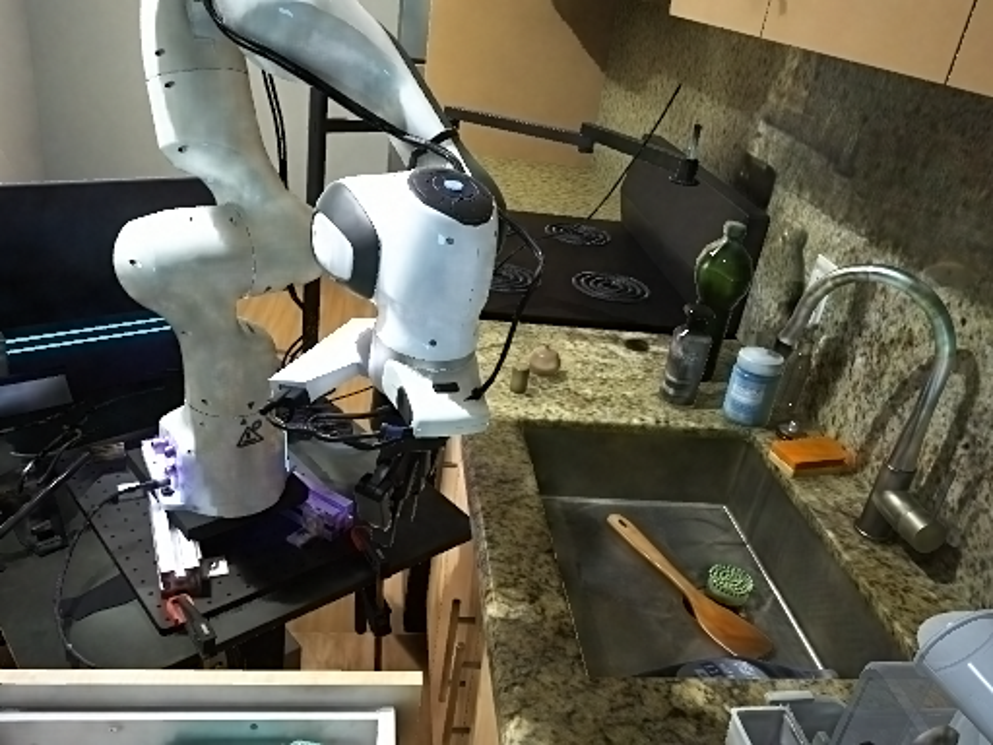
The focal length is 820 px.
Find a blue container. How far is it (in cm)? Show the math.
Location: (761, 390)
Edges: (727, 391), (773, 402)
Size in pixels = sqrt((773 - 727)^2 + (402 - 391)^2) = 47 px
Physical size: about 7.6 cm
Distance = focal length * physical size / size in pixels = 820 * 7.6 / 47 = 132.6 cm
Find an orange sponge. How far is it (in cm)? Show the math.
Location: (829, 458)
Edges: (772, 461), (841, 453)
Size in pixels = sqrt((841 - 772)^2 + (461 - 453)^2) = 69 px
Physical size: about 10.7 cm
Distance = focal length * physical size / size in pixels = 820 * 10.7 / 69 = 127.2 cm
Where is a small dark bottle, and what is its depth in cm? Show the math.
Location: (675, 392)
Edges: (675, 405), (697, 318)
Size in pixels = sqrt((697 - 675)^2 + (405 - 318)^2) = 90 px
Physical size: about 15.5 cm
Distance = focal length * physical size / size in pixels = 820 * 15.5 / 90 = 141.2 cm
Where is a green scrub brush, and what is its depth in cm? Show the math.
Location: (732, 592)
Edges: (707, 578), (748, 591)
Size in pixels = sqrt((748 - 707)^2 + (591 - 578)^2) = 43 px
Physical size: about 6.0 cm
Distance = focal length * physical size / size in pixels = 820 * 6.0 / 43 = 114.4 cm
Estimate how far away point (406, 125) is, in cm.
75.8
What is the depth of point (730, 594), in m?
1.178
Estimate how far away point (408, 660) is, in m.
1.918
